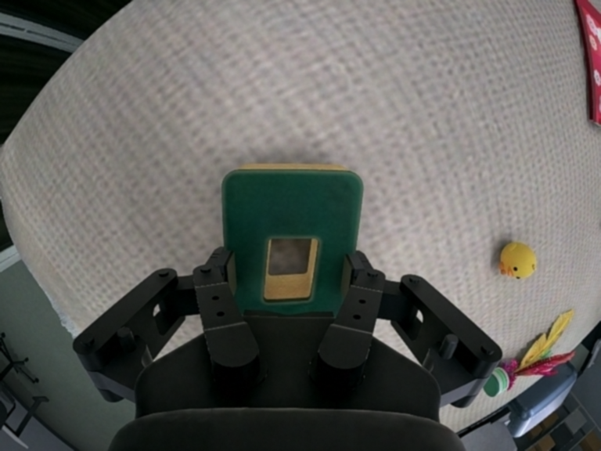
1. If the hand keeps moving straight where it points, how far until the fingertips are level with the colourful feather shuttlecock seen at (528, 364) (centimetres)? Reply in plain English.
The forward distance from the fingertips along the approach axis to the colourful feather shuttlecock is 1.3 cm.
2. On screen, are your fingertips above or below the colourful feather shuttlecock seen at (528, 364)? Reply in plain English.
The fingertips appear above the colourful feather shuttlecock seen at (528, 364) in the camera image.
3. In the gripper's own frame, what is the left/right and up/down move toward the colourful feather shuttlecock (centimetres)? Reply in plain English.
The end effector points straight at the colourful feather shuttlecock after shifting 33.6 cm to the right and 19.9 cm down.
